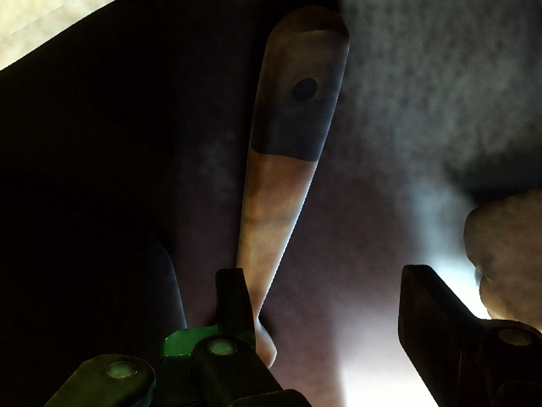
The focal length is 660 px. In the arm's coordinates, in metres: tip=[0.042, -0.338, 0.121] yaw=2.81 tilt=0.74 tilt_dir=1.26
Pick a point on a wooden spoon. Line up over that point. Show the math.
Wooden spoon: pixel (284, 158)
Where the gripper would land: (299, 146)
Error right in the picture ≈ -0.003 m
Error up in the picture ≈ -0.005 m
Picture right, in the arm's axes = (cos(yaw), sin(yaw)) = (cos(2.81), sin(2.81)) = (-0.946, 0.326)
Picture up, in the arm's axes = (-sin(yaw), cos(yaw)) = (-0.326, -0.946)
Move = error right × picture right + error up × picture up = -0.003 × (-0.946, 0.326) + (-0.005) × (-0.326, -0.946) = (0.004, 0.004) m
New position = tip + move = (0.042, -0.338) + (0.004, 0.004) = (0.046, -0.334) m
Length of the move = √(0.004² + 0.004²) = 0.006 m
Lined up before the move (within 0.02 m)? 0.006 < 0.02, so yes
